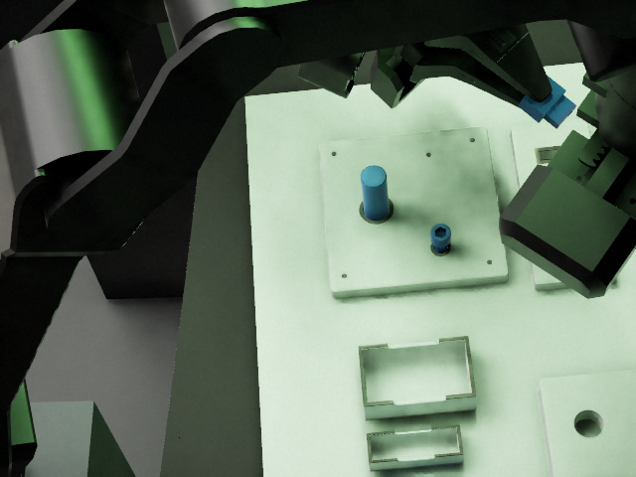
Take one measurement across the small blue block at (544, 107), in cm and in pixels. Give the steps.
Physical span ≈ 2.4 cm
Edge pixels: (534, 119), (563, 87)
Span in pixels = √((563 − 534)² + (119 − 87)²) = 43 px
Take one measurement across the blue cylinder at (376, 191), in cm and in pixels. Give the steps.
Physical span ≈ 1.5 cm
Edge pixels: (362, 193), (387, 191)
Span in pixels = √((387 − 362)² + (193 − 191)²) = 25 px
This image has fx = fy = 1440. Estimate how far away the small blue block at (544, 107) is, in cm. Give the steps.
Depth = focal length × physical span ÷ span in pixels = 1440 × 2.4 ÷ 43 = 80.4 cm
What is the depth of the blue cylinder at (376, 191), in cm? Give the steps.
Depth = focal length × physical span ÷ span in pixels = 1440 × 1.5 ÷ 25 = 86.4 cm
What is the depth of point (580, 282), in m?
0.69
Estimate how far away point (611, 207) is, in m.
0.69
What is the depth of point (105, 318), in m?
1.55
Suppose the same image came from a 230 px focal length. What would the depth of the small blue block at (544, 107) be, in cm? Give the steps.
Depth = focal length × physical span ÷ span in pixels = 230 × 2.4 ÷ 43 = 12.8 cm
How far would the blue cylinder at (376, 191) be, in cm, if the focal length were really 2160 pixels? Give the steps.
Depth = focal length × physical span ÷ span in pixels = 2160 × 1.5 ÷ 25 = 129.6 cm
